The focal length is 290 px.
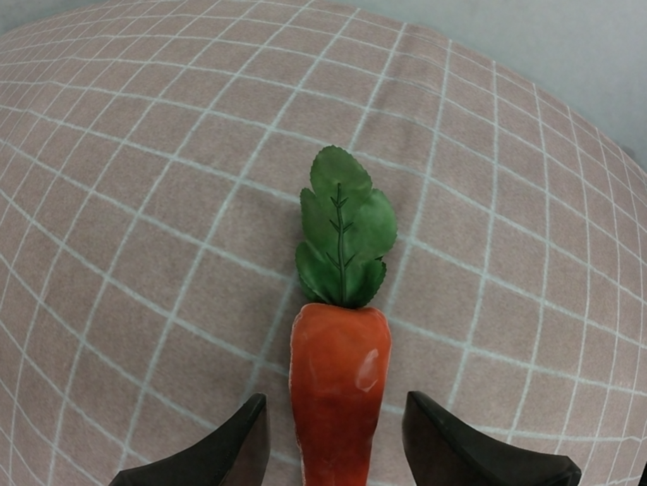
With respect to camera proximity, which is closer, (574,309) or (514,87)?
(574,309)

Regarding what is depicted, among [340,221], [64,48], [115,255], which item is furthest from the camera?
[64,48]

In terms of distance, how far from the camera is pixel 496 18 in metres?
0.17

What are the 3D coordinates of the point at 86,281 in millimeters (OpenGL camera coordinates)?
(-132, -22, -125)

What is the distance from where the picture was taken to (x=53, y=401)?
0.326ft

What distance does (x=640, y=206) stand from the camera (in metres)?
0.17

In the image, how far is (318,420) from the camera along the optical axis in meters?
0.09

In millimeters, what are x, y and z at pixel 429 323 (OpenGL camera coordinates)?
(51, -38, -130)

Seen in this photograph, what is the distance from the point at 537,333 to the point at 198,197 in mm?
203

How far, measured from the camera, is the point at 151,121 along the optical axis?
16.1 centimetres

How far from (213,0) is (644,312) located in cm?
51.2

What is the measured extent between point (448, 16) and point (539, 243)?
8.51 inches

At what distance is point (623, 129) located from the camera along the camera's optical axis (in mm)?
184

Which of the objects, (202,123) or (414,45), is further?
(414,45)

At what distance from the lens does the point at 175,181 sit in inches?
5.79

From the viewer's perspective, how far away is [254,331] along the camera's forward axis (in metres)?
0.12

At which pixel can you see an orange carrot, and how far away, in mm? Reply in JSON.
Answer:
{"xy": [343, 362], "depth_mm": 89}

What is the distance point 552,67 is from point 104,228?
389 millimetres
